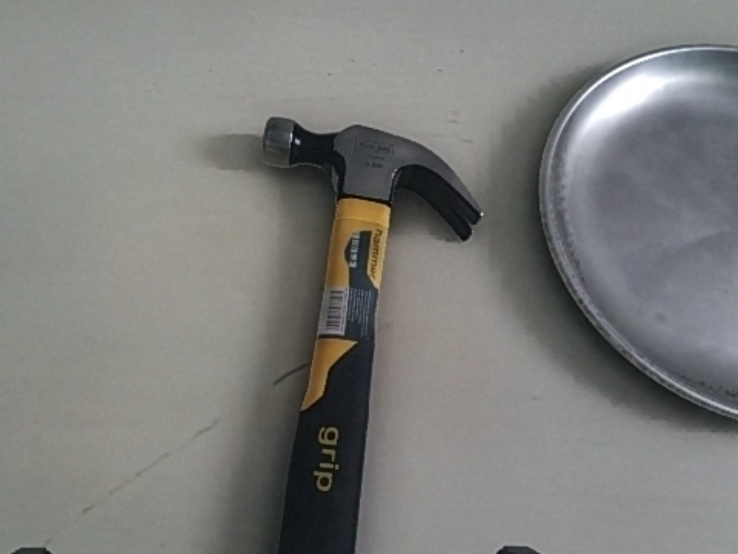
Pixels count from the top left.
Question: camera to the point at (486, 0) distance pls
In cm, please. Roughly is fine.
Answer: Around 39 cm.

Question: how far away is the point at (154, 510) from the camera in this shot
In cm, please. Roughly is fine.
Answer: Around 25 cm.

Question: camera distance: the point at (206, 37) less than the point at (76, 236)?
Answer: No.

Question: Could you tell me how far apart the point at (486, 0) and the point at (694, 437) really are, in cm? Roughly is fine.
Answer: Around 26 cm.

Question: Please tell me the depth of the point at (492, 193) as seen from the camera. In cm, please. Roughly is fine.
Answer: Around 34 cm.

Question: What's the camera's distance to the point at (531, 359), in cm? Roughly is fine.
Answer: Around 31 cm.

